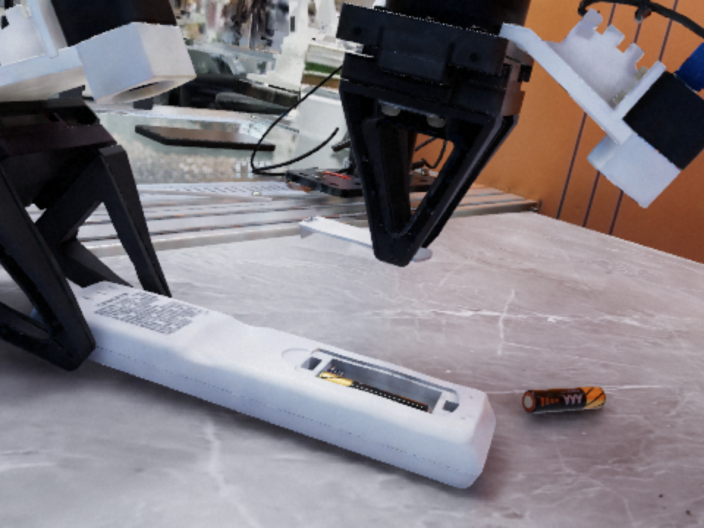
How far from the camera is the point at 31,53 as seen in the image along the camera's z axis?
0.282m

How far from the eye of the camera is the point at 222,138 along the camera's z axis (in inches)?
35.07

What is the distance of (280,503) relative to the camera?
0.228 metres

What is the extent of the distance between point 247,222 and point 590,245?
1.219ft

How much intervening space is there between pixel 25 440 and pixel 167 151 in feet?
1.933

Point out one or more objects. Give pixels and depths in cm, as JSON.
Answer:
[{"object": "white remote control", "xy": [181, 333], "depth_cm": 28.5}]

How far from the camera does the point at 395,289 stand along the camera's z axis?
1.512 ft

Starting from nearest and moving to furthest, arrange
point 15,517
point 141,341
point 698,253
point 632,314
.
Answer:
point 15,517 → point 141,341 → point 632,314 → point 698,253

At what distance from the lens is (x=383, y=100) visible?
28.7 cm

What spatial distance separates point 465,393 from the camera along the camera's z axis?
27.8cm

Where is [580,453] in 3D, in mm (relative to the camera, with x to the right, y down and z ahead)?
(94, 78, 293)

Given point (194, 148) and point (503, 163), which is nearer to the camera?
point (194, 148)

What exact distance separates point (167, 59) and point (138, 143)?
1.875 feet

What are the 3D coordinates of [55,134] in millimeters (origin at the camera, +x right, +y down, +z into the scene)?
(-122, -53, 305)

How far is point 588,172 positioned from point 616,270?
0.297 meters

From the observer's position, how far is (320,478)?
24.5 centimetres

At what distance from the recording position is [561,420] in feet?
1.051

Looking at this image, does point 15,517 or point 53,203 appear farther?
point 53,203
